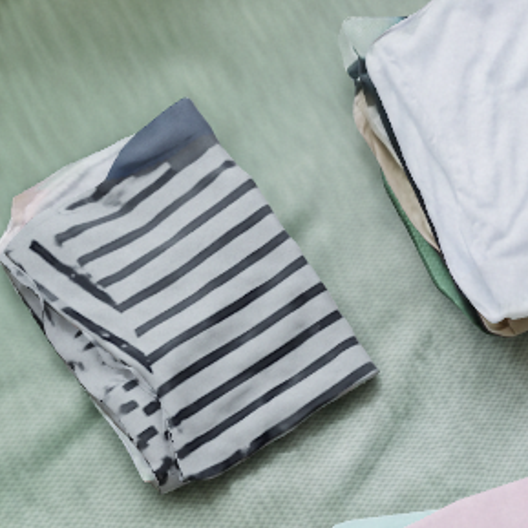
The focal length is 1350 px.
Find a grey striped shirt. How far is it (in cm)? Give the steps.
Location: (234, 315)
Endpoints: (98, 184), (273, 440)
Span in pixels = sqrt((273 - 98)**2 + (440 - 184)**2) = 310 px
True span ~ 32.8 cm
Distance = focal length * true span / span in pixels = 1350 * 32.8 / 310 = 142.8 cm
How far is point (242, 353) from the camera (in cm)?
137.1
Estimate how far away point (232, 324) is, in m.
1.375
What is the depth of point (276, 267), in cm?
139.6
